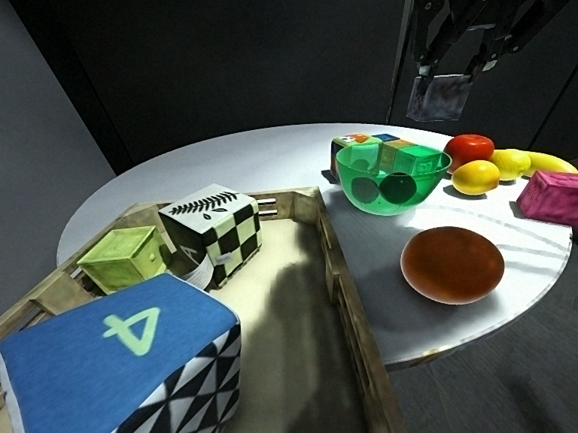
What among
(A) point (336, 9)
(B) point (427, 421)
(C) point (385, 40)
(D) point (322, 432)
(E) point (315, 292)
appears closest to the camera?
(D) point (322, 432)

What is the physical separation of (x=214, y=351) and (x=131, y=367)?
0.03m

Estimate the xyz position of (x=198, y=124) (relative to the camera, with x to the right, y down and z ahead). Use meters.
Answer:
(-0.456, -0.464, 1.013)

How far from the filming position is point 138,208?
0.950 ft

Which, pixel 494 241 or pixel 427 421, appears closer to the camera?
pixel 494 241

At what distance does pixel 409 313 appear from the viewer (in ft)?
0.62

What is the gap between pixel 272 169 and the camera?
1.698ft

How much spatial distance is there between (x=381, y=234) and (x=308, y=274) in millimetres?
126

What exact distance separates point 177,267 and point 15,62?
2.733 ft

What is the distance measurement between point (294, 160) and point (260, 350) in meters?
0.48

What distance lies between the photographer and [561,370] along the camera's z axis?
71.5 cm

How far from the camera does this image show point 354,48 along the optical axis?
99.9cm

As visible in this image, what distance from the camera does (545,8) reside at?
20.1 centimetres

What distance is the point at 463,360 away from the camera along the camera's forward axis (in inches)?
29.97

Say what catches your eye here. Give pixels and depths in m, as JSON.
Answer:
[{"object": "green bowl", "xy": [424, 168], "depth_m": 0.321}, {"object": "fern-print cube", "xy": [214, 238], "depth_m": 0.191}, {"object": "yellow fruit", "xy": [481, 183], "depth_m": 0.314}, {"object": "grey block", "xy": [441, 94], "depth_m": 0.276}]

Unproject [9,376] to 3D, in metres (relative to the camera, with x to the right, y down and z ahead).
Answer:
(-0.110, 0.063, 0.079)

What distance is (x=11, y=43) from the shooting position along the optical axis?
55.1cm

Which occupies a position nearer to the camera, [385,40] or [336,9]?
[336,9]
